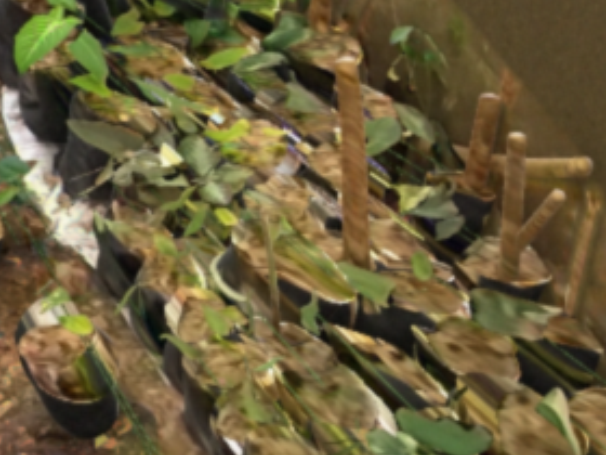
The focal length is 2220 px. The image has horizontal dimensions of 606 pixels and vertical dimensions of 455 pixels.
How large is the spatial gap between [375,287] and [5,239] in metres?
0.54

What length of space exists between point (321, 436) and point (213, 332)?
0.759 feet

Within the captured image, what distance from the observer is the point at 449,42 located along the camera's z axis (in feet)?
10.76

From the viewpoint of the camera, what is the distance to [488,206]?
128.01 inches

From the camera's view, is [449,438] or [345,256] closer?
[449,438]

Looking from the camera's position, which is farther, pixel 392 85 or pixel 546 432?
pixel 392 85

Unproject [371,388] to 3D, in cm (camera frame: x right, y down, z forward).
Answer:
(9.2, 21.7, 298.8)

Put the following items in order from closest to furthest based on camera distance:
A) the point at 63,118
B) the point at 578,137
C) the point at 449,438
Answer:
the point at 449,438
the point at 578,137
the point at 63,118

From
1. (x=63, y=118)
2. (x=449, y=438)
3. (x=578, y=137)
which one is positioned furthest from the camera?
(x=63, y=118)

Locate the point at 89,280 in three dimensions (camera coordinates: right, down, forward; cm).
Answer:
(-30.2, 7.5, 314.7)

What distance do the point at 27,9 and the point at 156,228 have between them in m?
0.44

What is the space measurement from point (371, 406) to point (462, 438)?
13.9 centimetres

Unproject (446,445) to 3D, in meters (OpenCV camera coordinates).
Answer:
(0.185, 0.280, 2.856)

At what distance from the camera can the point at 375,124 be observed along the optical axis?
10.715 ft

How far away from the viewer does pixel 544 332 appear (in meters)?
3.10

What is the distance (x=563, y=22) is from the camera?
3046 mm

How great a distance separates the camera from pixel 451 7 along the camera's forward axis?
3.26 meters

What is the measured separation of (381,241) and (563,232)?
0.26 metres

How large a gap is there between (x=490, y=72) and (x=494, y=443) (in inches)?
22.59

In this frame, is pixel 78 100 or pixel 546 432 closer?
pixel 546 432

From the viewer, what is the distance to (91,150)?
3215 mm

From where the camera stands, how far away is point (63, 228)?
10.483 ft

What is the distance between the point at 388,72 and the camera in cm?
335.6
